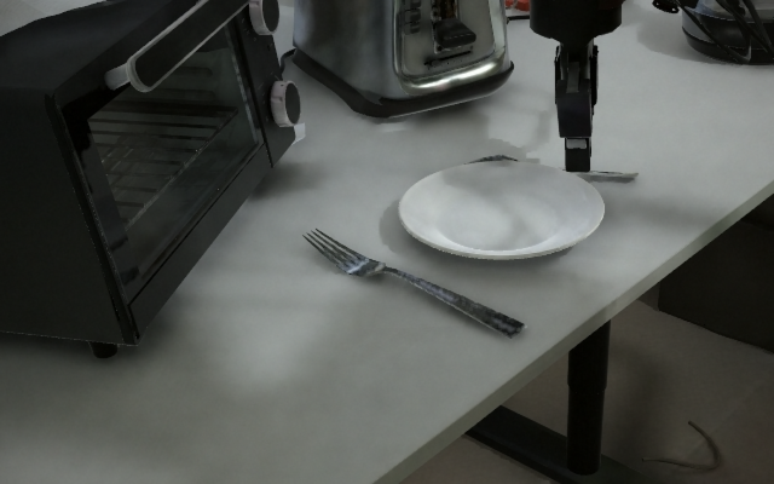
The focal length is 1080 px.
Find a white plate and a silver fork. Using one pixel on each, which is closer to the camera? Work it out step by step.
White plate: pixel (438, 212), depth ≈ 93.4 cm
Silver fork: pixel (491, 321), depth ≈ 78.2 cm
Comparison: 78.2 < 93.4
Answer: silver fork
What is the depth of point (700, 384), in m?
1.919
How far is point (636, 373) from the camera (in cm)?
195.6
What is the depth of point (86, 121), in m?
0.699
